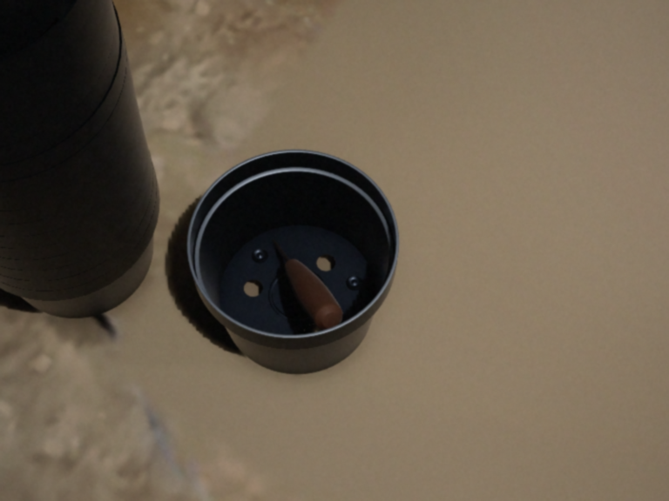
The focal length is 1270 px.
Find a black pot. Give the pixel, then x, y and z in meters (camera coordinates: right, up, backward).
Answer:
[298,189], at (-0.026, 0.044, -0.920)

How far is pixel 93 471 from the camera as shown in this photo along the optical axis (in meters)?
0.891

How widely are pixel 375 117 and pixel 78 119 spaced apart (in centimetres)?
39.6

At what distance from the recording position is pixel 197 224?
2.876 feet

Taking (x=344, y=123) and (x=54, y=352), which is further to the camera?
(x=344, y=123)

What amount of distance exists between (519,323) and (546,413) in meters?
0.071

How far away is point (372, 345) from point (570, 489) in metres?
0.173

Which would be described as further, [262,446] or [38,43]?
[262,446]

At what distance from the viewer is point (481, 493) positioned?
88.2 centimetres

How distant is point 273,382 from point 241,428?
0.134ft

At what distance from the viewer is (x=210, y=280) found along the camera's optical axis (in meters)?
0.904

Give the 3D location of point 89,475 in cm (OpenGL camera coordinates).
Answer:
(-17.1, -15.7, -89.0)

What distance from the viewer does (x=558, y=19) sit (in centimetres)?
106.4

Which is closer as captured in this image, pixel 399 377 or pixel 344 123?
pixel 399 377

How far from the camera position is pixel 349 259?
37.17 inches

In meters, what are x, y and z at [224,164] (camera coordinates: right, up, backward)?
(-0.087, 0.068, -1.004)

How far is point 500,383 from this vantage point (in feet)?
3.013

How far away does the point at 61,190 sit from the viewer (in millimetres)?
713
